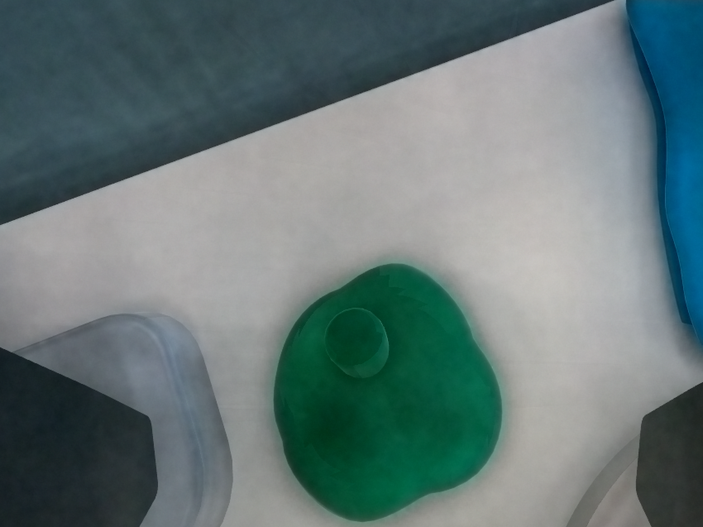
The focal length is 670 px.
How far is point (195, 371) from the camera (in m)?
0.159
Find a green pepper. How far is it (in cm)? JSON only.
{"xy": [399, 433], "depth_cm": 13.3}
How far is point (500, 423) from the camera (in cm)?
14.3
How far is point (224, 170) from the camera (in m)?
0.181
